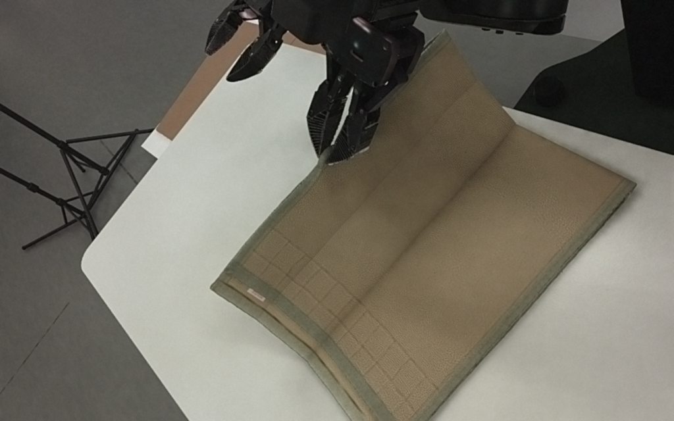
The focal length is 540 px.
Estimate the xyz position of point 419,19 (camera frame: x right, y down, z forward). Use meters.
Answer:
(0.322, -0.746, 2.105)

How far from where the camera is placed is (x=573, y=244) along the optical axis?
586mm

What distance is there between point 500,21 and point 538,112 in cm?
93.9

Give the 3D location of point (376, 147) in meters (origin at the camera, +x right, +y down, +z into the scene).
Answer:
(0.048, -0.075, 0.646)

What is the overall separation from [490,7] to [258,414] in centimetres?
55.6

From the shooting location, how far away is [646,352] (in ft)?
1.674

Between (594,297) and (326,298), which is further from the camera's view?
(326,298)

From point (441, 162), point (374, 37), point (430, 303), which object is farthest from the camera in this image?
point (441, 162)

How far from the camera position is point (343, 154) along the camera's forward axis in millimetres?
574

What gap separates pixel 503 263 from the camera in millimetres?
617

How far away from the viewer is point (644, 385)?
499 mm

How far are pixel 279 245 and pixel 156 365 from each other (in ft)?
1.128

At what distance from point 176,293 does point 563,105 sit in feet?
3.041

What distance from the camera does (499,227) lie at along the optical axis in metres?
0.639

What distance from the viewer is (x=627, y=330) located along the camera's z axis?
527mm

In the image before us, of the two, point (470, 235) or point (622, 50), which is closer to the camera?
point (470, 235)

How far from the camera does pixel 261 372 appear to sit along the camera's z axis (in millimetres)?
727

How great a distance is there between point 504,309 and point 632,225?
0.160 metres

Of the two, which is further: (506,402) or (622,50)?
(622,50)

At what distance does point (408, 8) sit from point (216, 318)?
0.543 m

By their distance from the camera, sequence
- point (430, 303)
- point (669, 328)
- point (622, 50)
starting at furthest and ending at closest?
1. point (622, 50)
2. point (430, 303)
3. point (669, 328)

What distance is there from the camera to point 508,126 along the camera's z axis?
687 millimetres

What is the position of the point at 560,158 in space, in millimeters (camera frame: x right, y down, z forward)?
(263, -62, 635)
